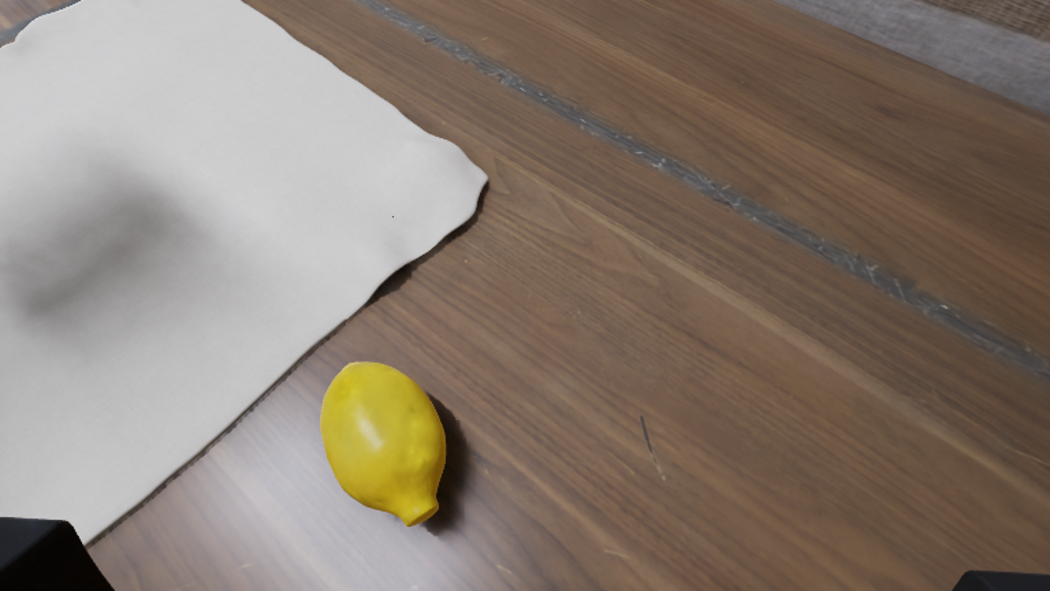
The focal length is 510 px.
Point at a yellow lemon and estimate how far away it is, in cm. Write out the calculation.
Location: (372, 424)
Endpoints: (382, 363), (382, 511)
Size in pixels = 511 - 363 = 148 px
Physical size: about 7.3 cm
Distance from the camera = focal length * physical size / size in pixels = 510 * 7.3 / 148 = 25.2 cm
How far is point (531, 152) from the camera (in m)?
0.414
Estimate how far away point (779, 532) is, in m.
0.279
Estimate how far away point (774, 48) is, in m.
0.486
